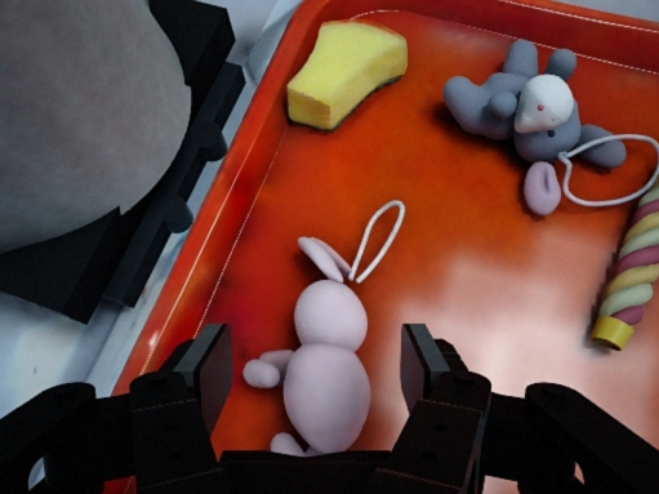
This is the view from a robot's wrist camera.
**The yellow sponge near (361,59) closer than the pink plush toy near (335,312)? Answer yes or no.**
No.

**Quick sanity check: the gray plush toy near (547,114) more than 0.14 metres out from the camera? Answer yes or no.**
Yes.

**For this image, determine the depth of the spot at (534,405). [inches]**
4 inches.

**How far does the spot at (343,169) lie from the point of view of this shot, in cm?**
26 centimetres.

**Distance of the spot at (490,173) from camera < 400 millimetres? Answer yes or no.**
Yes.

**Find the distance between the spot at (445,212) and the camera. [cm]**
25 centimetres.

